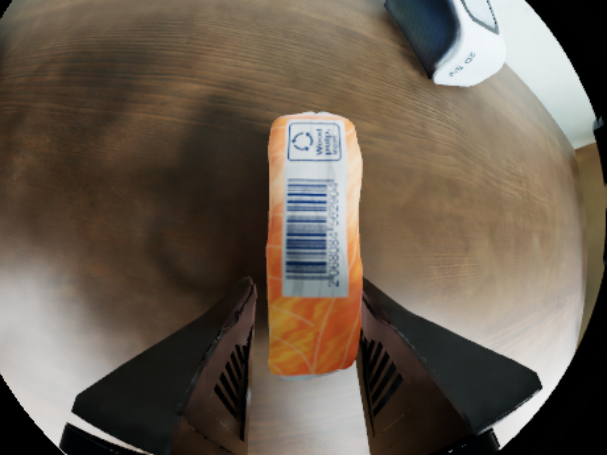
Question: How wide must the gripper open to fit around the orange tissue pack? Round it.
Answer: 2 cm

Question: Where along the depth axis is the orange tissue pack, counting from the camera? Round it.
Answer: 6 cm

